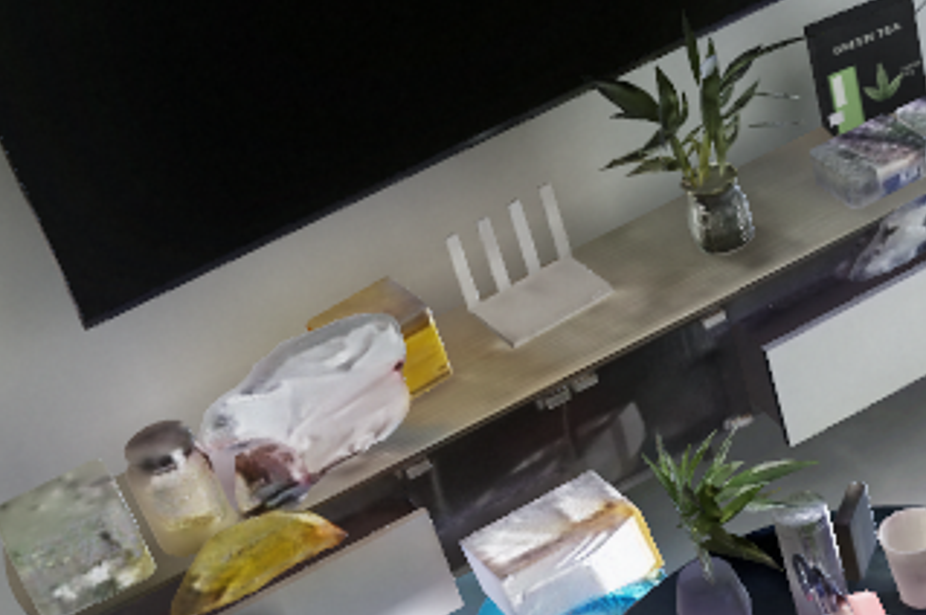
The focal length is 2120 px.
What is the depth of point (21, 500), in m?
3.259
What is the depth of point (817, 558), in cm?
268.1
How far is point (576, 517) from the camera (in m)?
3.352
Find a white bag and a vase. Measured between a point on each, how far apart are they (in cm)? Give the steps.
White bag: pixel (349, 393), depth ≈ 326.4 cm
Vase: pixel (727, 224), depth ≈ 348.6 cm
Offset across the image ≈ 67.0 cm
Depth offset = 348.6 - 326.4 = 22.2 cm
Straight-line distance = √(offset across the image² + depth offset²) = √(67.0² + 22.2²) = 70.6 cm
